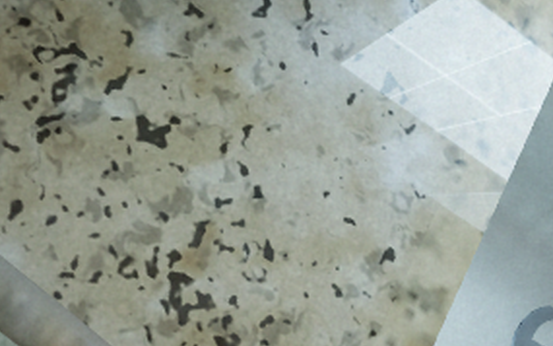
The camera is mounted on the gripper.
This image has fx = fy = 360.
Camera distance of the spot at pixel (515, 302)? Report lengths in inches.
I'd estimate 20.1in.
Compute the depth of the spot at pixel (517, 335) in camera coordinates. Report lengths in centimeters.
That's 50.6cm.
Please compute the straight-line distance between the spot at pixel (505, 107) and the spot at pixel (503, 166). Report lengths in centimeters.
About 2.5cm, straight-line.
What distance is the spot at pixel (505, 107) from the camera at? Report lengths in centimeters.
18.5cm, roughly.
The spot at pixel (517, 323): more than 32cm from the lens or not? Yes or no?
yes
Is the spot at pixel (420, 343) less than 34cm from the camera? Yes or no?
yes
